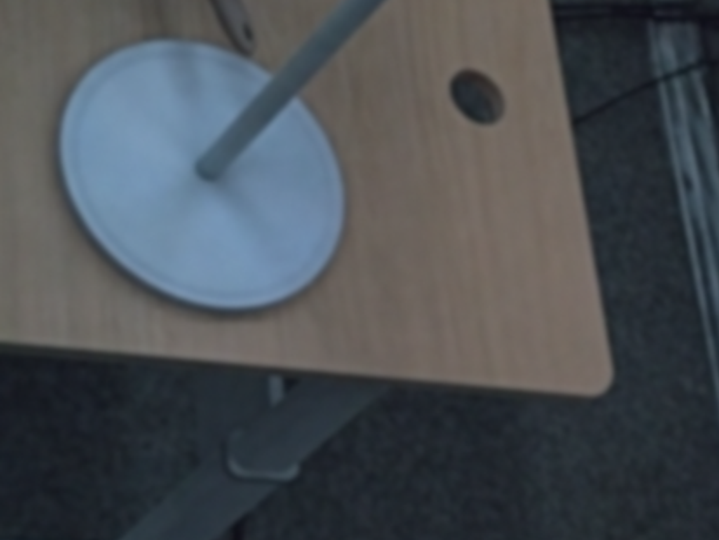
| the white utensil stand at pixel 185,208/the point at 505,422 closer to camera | the white utensil stand at pixel 185,208 |
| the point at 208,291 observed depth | 1.22 m |
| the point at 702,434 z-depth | 2.20 m |
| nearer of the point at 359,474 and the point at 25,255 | the point at 25,255 |
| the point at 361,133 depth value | 1.36 m |
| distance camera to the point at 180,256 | 1.23 m |
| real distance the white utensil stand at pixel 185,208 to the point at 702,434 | 1.13 m |
